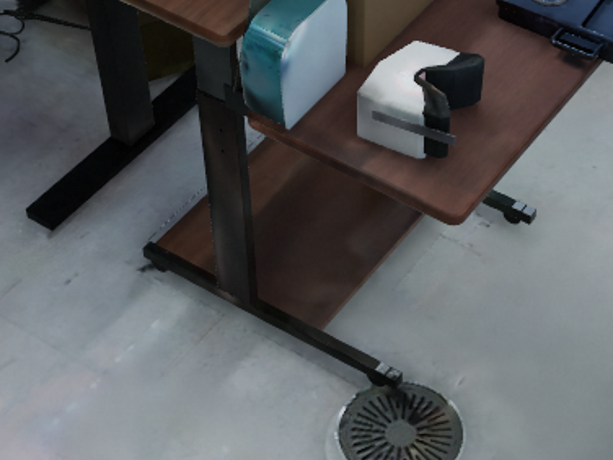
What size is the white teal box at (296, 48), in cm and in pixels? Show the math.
Physical size ≈ 22.4 cm
Endpoints: (244, 101), (345, 0)
Apparent size = √((345 - 244)² + (101 - 0)²) = 143 px
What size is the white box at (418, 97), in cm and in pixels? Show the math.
Physical size ≈ 18.3 cm
Endpoints: (406, 154), (430, 44)
Apparent size = √((430 - 406)² + (154 - 44)²) = 113 px
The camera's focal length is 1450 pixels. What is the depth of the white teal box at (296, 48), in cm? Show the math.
Distance from the camera = focal length × physical size / apparent size = 1450 × 22.4 / 143 = 227.1 cm
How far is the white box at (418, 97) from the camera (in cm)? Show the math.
Distance from the camera = focal length × physical size / apparent size = 1450 × 18.3 / 113 = 234.8 cm
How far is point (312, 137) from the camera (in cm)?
226.4
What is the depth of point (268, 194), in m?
2.956
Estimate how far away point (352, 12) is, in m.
2.299
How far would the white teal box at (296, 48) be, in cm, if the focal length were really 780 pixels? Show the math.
Distance from the camera = focal length × physical size / apparent size = 780 × 22.4 / 143 = 122.2 cm
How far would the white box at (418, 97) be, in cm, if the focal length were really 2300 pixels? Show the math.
Distance from the camera = focal length × physical size / apparent size = 2300 × 18.3 / 113 = 372.5 cm
